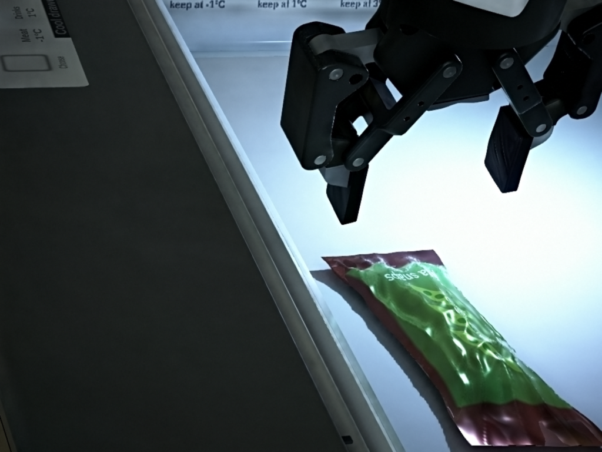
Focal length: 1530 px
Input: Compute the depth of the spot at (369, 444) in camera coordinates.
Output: ~0.473 m
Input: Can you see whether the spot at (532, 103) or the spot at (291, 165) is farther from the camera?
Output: The spot at (291, 165)
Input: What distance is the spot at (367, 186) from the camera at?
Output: ~0.899 m
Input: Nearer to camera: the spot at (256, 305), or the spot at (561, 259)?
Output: The spot at (256, 305)
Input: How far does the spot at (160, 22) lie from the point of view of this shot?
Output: ~0.745 m
